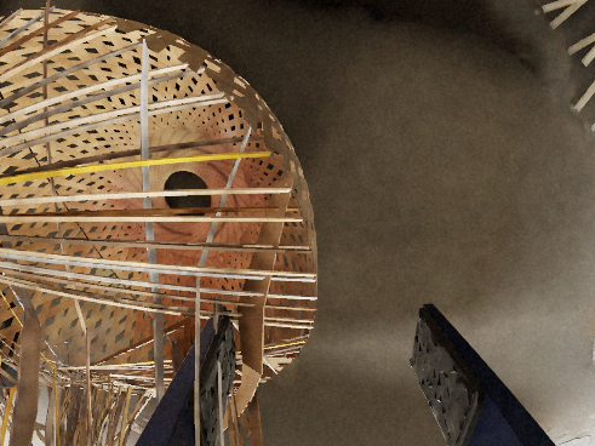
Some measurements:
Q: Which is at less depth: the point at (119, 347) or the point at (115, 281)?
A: the point at (115, 281)
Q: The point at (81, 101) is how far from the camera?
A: 6.7 cm
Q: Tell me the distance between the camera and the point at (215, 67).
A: 14.9 cm
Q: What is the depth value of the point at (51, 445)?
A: 12.9 cm
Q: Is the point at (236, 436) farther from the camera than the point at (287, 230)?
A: no
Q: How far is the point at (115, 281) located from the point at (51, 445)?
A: 13.7 cm
